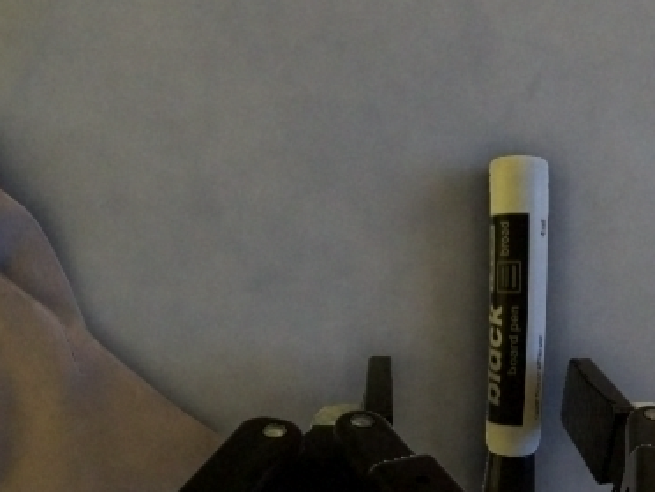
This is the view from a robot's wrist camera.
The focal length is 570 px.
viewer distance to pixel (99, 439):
18 centimetres
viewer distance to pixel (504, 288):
16 centimetres
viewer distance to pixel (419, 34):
19 centimetres
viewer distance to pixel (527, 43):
18 centimetres
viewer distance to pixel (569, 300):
18 centimetres
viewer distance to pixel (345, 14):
19 centimetres
